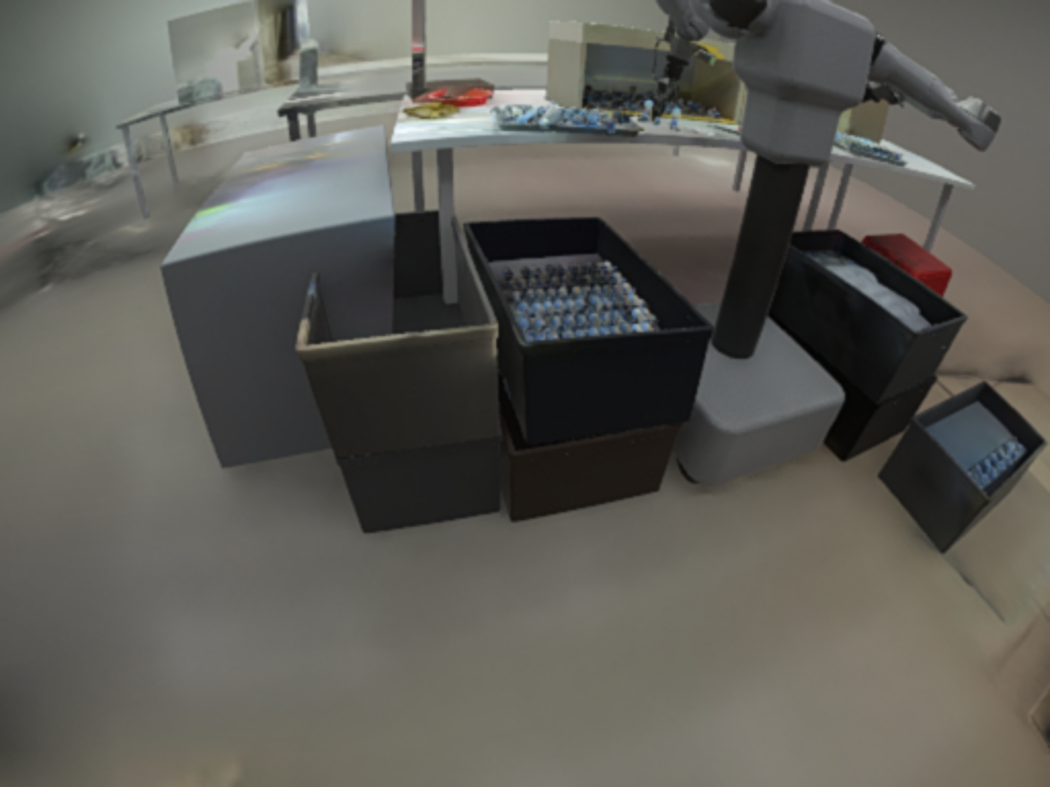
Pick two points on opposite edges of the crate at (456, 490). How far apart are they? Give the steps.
Physical span ≈ 33.0 cm
Opposite edges: (350, 496), (500, 470)
Apparent span = sqrt((500 - 350)^2 + (496 - 470)^2) = 152 px
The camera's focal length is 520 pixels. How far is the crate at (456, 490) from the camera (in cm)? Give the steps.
Distance = focal length * physical span / apparent span = 520 * 33.0 / 152 = 112.9 cm
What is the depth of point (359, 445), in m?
0.96
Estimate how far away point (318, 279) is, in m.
1.01
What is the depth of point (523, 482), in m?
1.10
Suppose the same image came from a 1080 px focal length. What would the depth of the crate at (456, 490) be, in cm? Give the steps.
Distance = focal length * physical span / apparent span = 1080 * 33.0 / 152 = 234.5 cm
